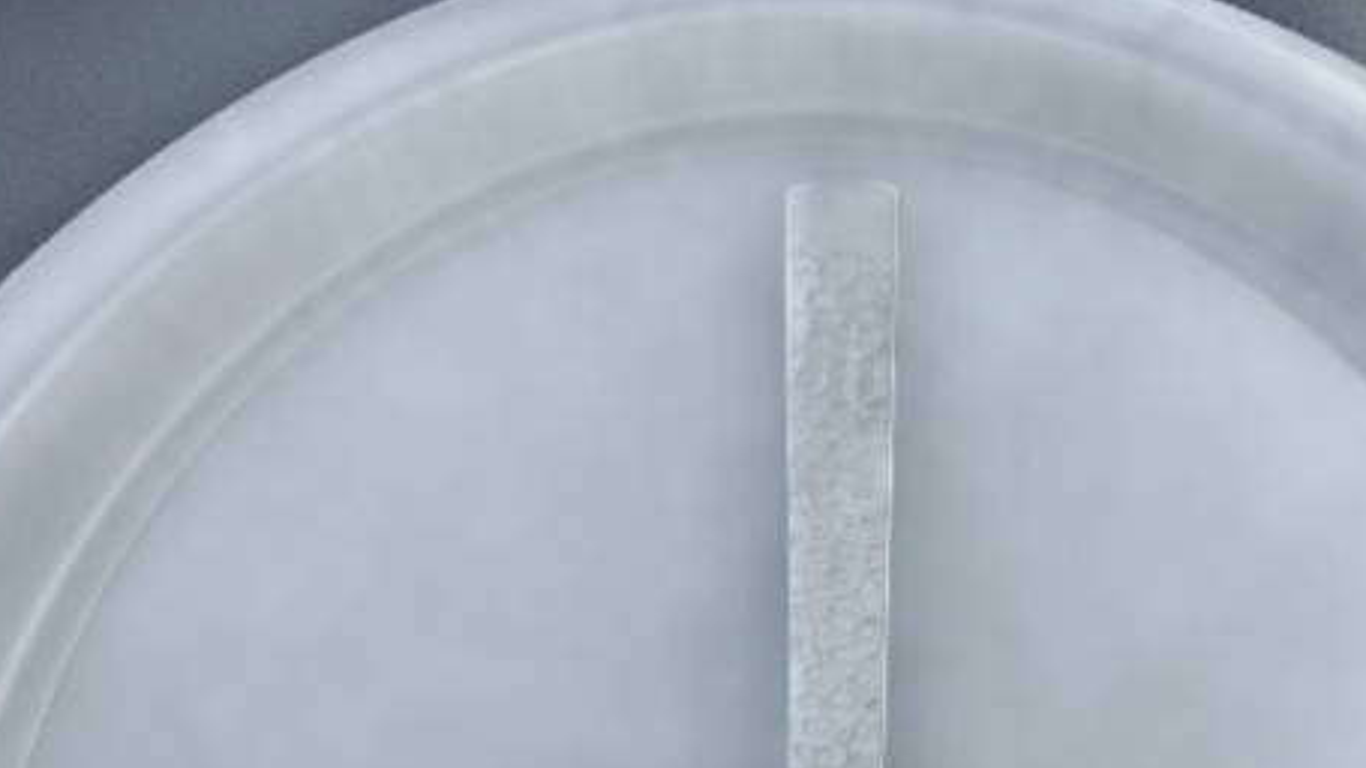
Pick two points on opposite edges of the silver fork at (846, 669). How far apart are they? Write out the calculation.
Actual size ≈ 1.1 cm
Opposite edges: (786, 669), (887, 669)
Size in the image = 887 - 786 = 101 px
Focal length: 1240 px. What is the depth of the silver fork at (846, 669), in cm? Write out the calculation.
Depth = focal length * actual size / size in the image = 1240 * 1.1 / 101 = 13.5 cm
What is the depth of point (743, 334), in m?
0.186
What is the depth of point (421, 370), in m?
0.184
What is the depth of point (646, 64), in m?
0.200
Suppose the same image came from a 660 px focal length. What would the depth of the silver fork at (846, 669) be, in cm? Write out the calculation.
Depth = focal length * actual size / size in the image = 660 * 1.1 / 101 = 7.2 cm
